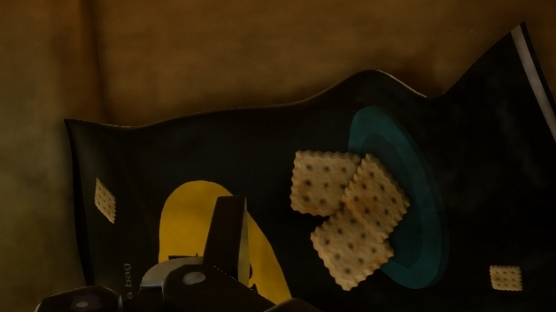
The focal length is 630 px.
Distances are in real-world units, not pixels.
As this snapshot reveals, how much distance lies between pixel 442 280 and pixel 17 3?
0.15 meters

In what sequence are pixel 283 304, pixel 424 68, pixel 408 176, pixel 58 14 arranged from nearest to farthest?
1. pixel 283 304
2. pixel 408 176
3. pixel 424 68
4. pixel 58 14

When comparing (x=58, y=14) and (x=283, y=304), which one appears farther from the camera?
(x=58, y=14)

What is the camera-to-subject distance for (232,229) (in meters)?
0.14

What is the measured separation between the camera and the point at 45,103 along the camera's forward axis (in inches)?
8.08

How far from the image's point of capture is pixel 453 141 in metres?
0.16

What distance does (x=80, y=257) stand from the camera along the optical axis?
8.70 inches

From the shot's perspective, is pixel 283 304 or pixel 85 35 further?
pixel 85 35

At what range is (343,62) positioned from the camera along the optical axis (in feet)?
0.63

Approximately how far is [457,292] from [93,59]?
14.5 cm

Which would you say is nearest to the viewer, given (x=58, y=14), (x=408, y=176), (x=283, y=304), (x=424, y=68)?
(x=283, y=304)

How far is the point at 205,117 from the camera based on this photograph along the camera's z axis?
0.18 m

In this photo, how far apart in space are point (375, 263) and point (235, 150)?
50 mm

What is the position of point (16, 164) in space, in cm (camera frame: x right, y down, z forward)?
(-8.0, 0.3, 19.5)

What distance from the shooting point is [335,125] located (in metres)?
0.17

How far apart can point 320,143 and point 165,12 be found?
0.08 meters

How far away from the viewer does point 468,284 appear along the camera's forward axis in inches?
6.58

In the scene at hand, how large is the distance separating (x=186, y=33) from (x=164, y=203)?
0.06 m

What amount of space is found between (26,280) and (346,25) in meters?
0.13

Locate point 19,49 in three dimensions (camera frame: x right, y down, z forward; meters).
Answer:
(-0.079, -0.033, 0.195)

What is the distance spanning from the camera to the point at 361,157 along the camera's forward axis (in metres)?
0.16

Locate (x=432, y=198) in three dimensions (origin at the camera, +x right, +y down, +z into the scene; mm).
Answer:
(39, 11, 160)
